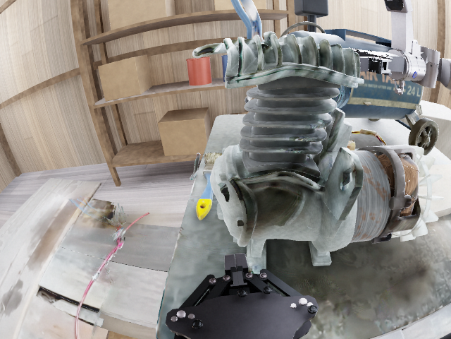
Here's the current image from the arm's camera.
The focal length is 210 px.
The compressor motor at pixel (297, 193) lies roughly 8.1 cm from the fingertips.
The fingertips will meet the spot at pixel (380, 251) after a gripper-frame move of 22.2 cm to the right, 6.5 cm down and 3.9 cm forward.
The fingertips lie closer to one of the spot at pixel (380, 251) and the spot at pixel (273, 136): the spot at pixel (273, 136).
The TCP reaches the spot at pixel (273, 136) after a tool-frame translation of 3.6 cm to the right, 9.4 cm up and 3.6 cm forward.
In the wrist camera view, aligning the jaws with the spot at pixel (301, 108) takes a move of 5.6 cm to the right and 12.0 cm up.
